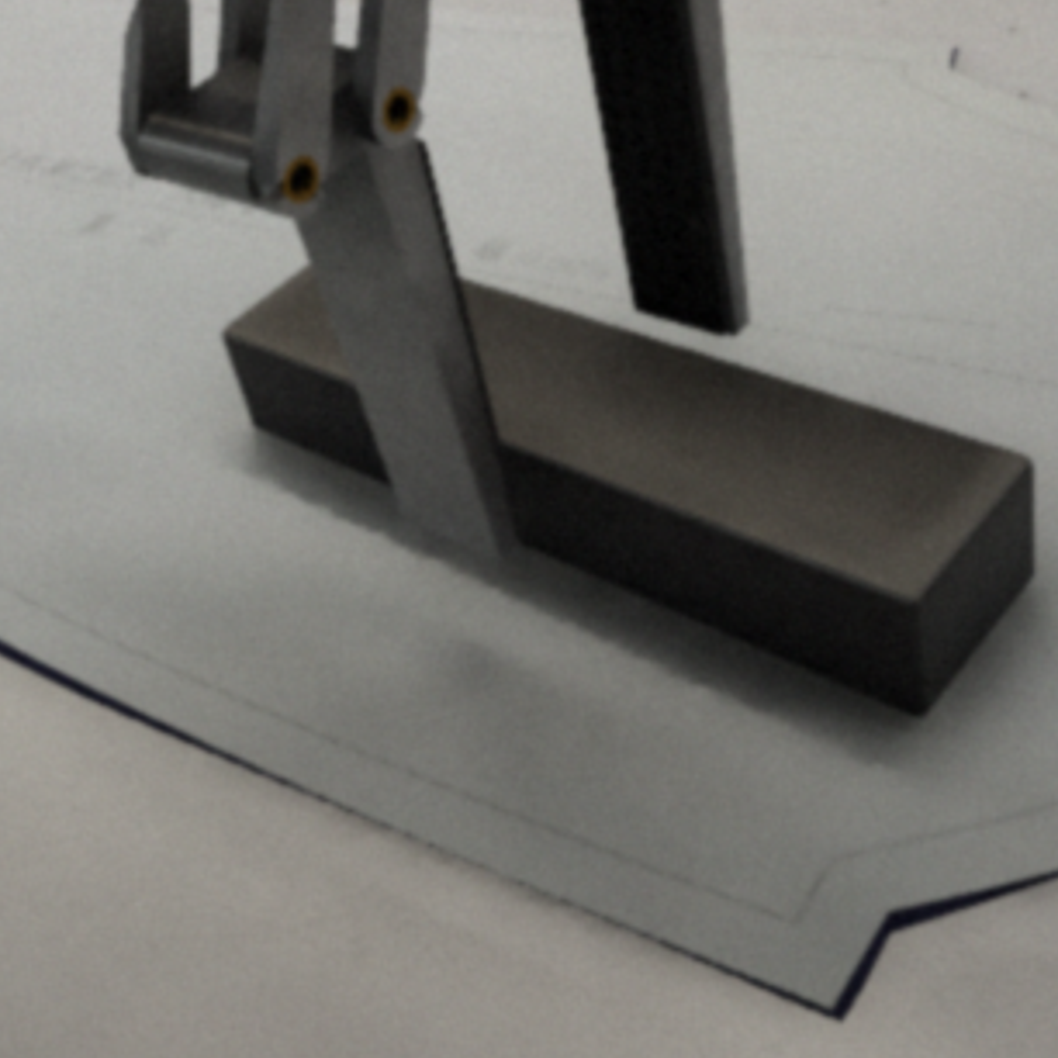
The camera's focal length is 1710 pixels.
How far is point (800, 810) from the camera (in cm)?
24.7
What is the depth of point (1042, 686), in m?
0.255
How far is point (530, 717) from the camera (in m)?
0.273
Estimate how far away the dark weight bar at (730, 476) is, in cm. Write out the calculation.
True size ~ 4.2 cm
Edges: (687, 615), (763, 373)
Apparent size = sqrt((763 - 687)**2 + (615 - 373)**2) = 254 px
Distance from the camera = focal length * true size / apparent size = 1710 * 4.2 / 254 = 28.3 cm
